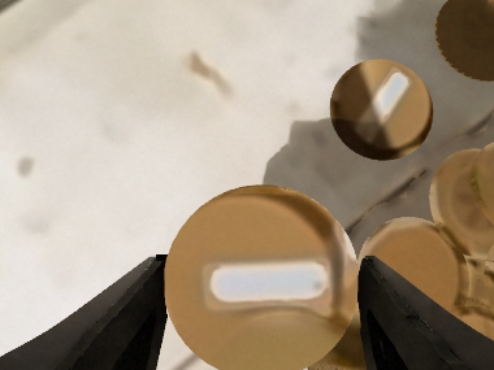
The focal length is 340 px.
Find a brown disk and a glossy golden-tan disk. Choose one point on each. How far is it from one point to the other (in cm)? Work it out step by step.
Brown disk: at (489, 46), depth ≈ 18.5 cm
Glossy golden-tan disk: at (286, 259), depth ≈ 9.4 cm
Offset in the image plane ≈ 14.6 cm
Depth offset = 18.5 − 9.4 = 9.1 cm
Total distance = √(offset in the image plane² + depth offset²) = √(14.6² + 9.1²) = 17.2 cm
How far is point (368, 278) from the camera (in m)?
0.084
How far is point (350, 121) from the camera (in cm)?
17.7
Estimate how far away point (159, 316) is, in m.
0.089
